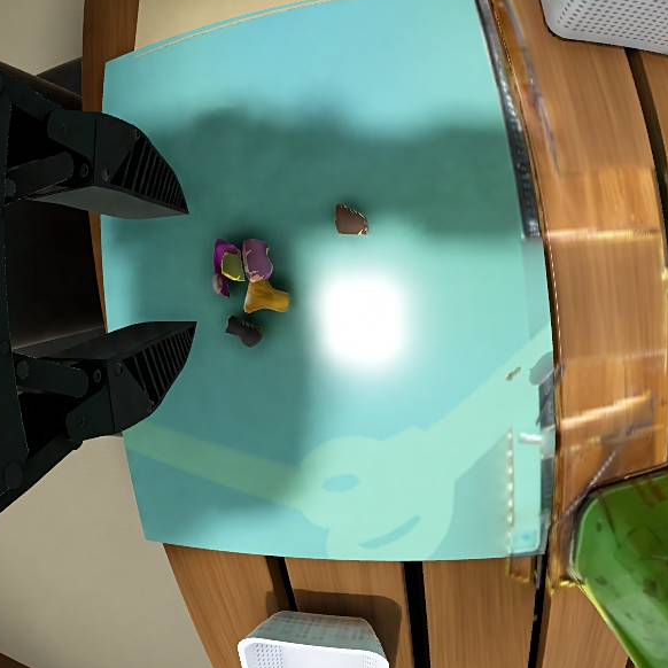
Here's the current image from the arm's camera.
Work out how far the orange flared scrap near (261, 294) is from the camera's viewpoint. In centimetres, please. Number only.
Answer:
19.4
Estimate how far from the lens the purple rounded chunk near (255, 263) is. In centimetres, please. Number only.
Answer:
19.3
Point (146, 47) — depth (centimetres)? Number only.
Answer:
19.7
